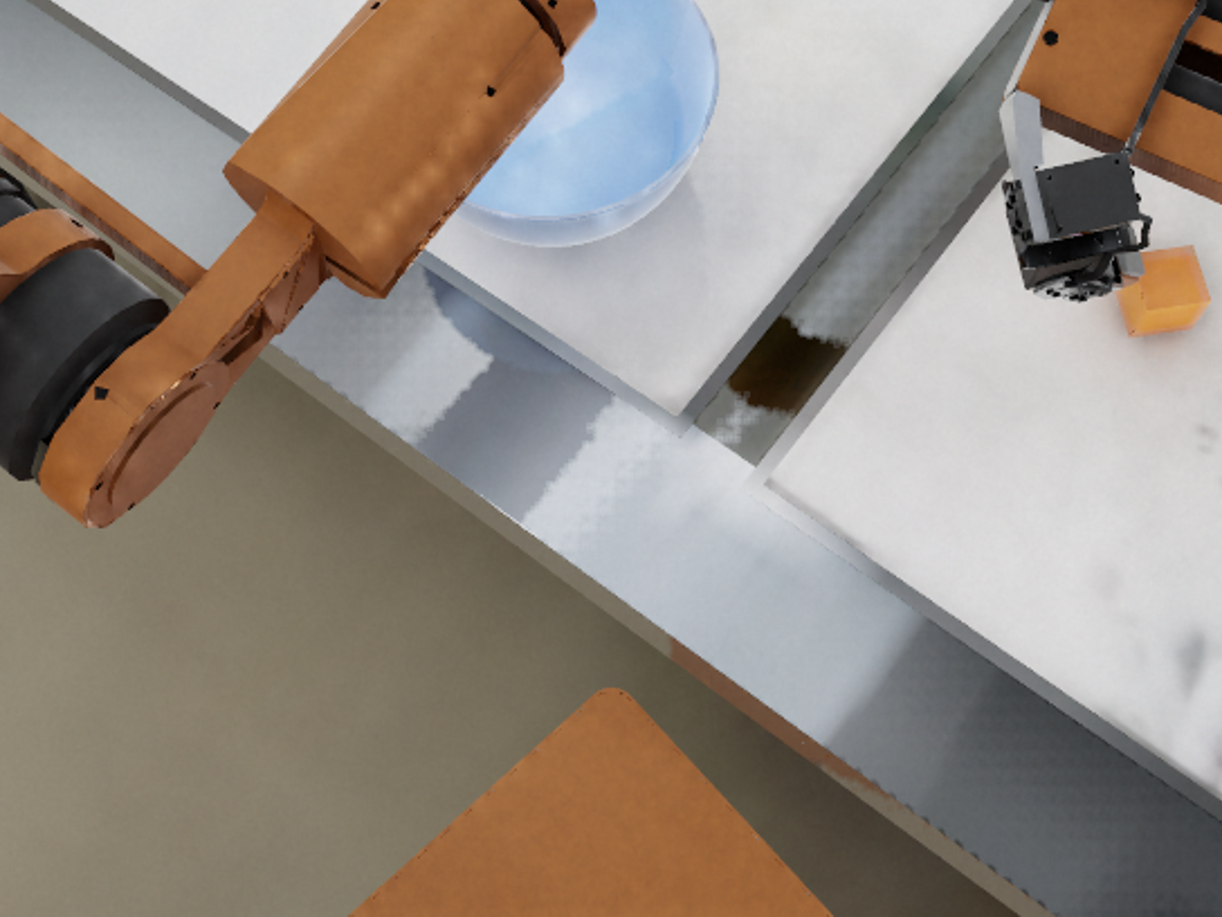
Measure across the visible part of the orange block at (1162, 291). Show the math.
Actual size ≈ 4.0 cm
Endpoints: (1116, 299), (1205, 284)
Size in pixels = √((1205 − 1116)² + (299 − 284)²) = 90 px
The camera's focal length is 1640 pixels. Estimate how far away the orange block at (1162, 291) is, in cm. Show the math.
Distance = focal length × actual size ÷ size in pixels = 1640 × 4.0 ÷ 90 = 72.9 cm
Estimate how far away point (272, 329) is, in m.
0.586
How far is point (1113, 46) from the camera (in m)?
0.557
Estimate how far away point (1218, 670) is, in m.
0.677
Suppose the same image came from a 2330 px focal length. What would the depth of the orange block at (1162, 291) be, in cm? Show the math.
Distance = focal length × actual size ÷ size in pixels = 2330 × 4.0 ÷ 90 = 103.6 cm
